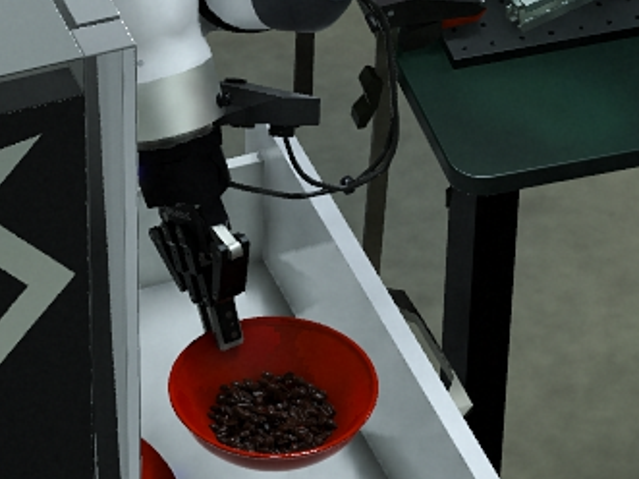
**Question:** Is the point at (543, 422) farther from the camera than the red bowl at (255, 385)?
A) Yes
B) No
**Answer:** A

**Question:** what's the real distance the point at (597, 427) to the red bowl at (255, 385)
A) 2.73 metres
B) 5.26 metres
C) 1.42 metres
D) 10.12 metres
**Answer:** C

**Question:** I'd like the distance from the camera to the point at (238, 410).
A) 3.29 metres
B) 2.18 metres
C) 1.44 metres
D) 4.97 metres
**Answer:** A

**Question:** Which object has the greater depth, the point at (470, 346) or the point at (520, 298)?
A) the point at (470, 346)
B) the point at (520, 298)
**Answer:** B

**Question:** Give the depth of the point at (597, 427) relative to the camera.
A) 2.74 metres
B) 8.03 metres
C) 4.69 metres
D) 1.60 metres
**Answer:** C

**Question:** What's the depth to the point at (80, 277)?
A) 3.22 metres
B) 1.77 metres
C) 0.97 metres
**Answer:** B

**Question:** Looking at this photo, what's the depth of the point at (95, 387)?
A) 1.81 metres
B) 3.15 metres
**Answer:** A

